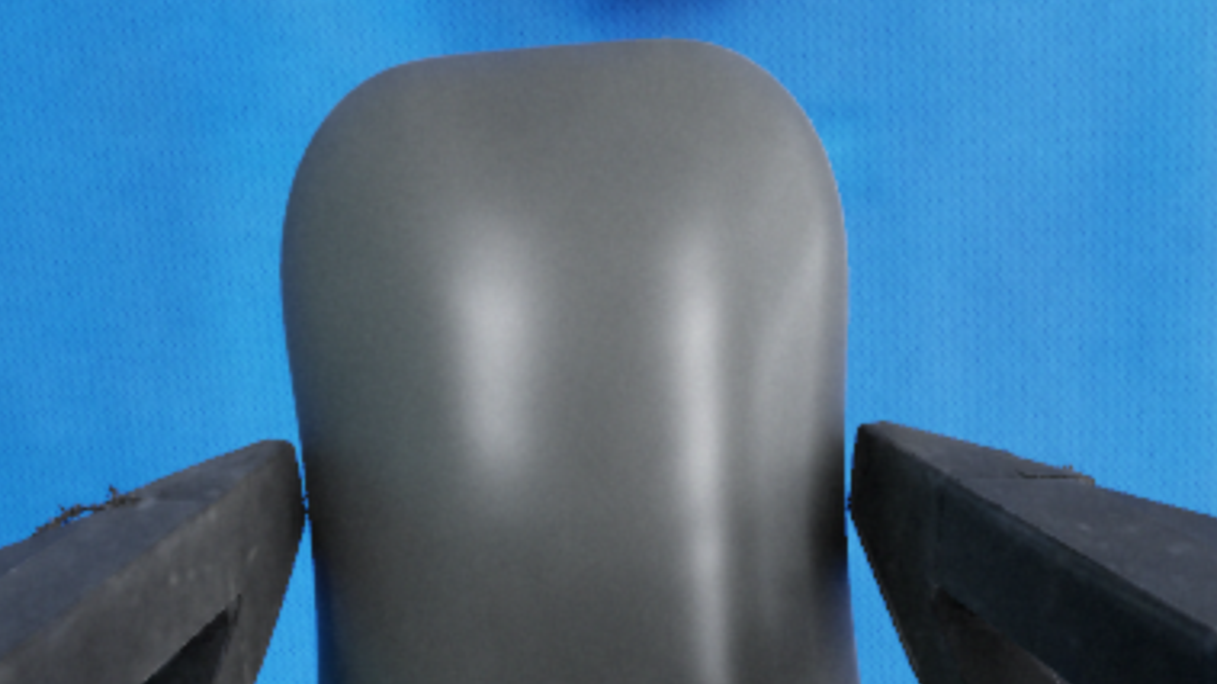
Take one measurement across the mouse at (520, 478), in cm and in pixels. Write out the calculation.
True span ≈ 5.8 cm
Opposite edges: (305, 487), (844, 466)
Apparent span = √((844 - 305)² + (487 - 466)²) = 539 px
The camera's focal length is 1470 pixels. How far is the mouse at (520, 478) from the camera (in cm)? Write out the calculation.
Distance = focal length × true span / apparent span = 1470 × 5.8 / 539 = 15.8 cm
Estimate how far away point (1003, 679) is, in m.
0.137
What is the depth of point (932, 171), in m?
0.298
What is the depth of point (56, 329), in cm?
31.6
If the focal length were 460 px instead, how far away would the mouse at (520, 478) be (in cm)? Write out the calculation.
Distance = focal length × true span / apparent span = 460 × 5.8 / 539 = 4.9 cm
